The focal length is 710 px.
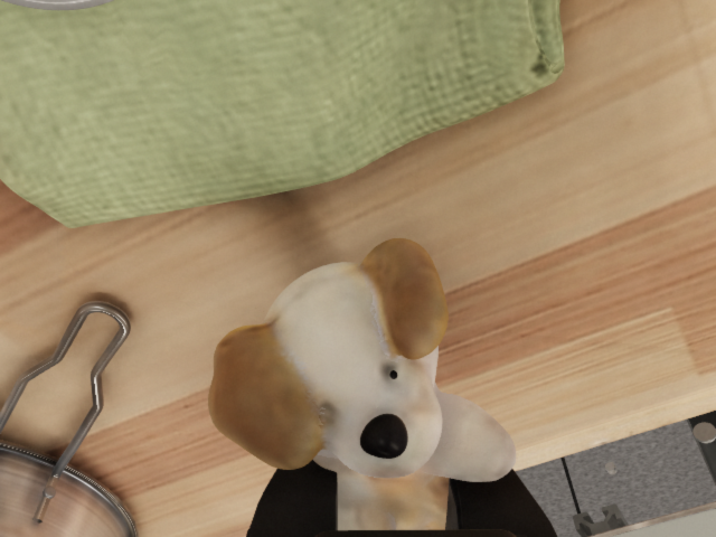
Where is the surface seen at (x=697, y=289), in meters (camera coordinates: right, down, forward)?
(0.079, 0.005, 0.165)

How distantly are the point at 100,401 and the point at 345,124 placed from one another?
0.104 m

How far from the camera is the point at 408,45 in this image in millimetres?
120

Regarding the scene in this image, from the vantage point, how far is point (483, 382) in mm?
186

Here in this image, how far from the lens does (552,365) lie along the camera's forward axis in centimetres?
18.2

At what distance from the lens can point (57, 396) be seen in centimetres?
18.8

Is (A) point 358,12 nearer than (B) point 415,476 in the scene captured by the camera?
Yes

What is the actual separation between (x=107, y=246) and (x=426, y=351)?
8.0cm

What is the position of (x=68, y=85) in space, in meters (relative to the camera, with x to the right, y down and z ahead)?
(-0.048, -0.030, 0.119)

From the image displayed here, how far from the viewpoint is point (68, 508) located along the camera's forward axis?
0.203m

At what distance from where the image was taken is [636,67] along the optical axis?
0.424 feet

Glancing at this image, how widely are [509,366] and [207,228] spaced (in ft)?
0.275

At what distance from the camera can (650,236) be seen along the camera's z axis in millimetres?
155

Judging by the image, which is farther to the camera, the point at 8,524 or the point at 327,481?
the point at 8,524

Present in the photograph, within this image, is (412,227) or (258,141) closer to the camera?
(258,141)

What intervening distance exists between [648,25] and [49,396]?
0.542 ft

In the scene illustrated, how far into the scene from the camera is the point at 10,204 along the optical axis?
5.80 inches
